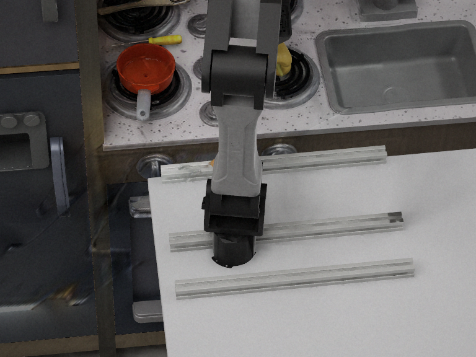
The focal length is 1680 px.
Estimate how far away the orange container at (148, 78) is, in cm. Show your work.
Actual size ~ 8.2 cm
Endpoints: (126, 88), (175, 67)
Size in pixels = sqrt((175 - 126)**2 + (88 - 67)**2) = 53 px
Depth = focal length * actual size / size in pixels = 1680 * 8.2 / 53 = 259.9 cm
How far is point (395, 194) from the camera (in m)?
2.431
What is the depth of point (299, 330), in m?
2.266
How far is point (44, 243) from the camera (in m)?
2.695
